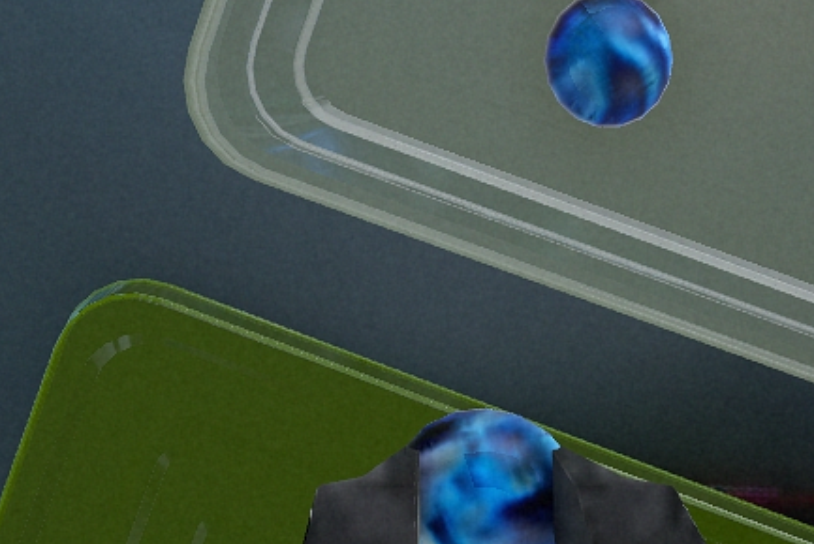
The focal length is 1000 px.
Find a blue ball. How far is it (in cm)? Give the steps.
Position in the image: (583, 51)
Endpoints: (545, 58), (673, 58)
Span in pixels = 673 - 545 = 128 px
Actual span ≈ 2.7 cm
Distance = focal length · actual span / span in pixels = 1000 · 2.7 / 128 = 21.1 cm
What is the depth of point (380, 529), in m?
0.112
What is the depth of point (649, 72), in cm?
20.9
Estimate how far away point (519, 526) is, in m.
0.145
